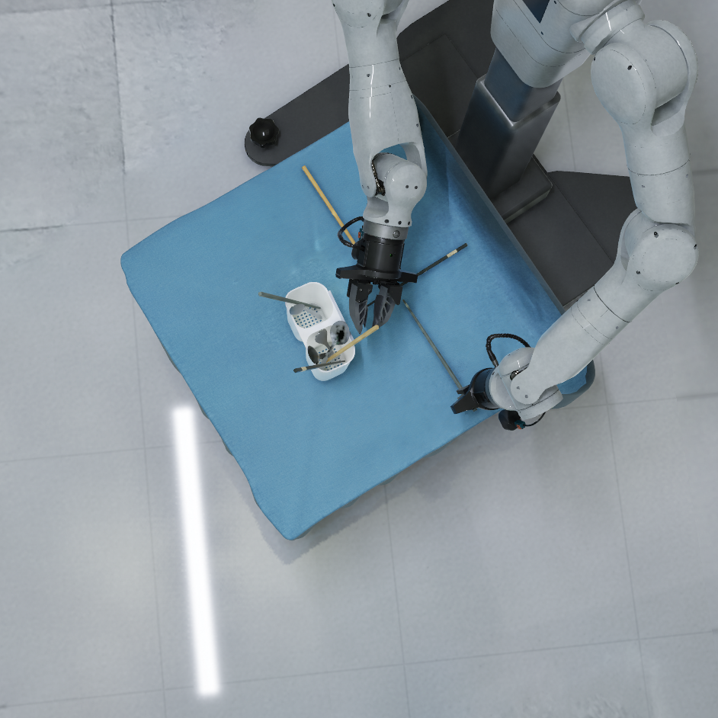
How much distance separates the camera from pixel (251, 325)? Give it in feet. A rough figure will do. Reply in plain English.
=> Estimated at 9 feet.
Range to pixel (322, 170)? Give it in feet. A rough figure will do. Reply in plain English.
=> Roughly 9 feet from the viewpoint.
Given pixel (564, 302) and pixel (429, 409), return the one farther from the camera. Reply in plain English.
=> Pixel (564, 302) is further.
Is pixel (327, 513) less than 4 feet from the camera? Write 1 for yes and 0 for no.
=> 0
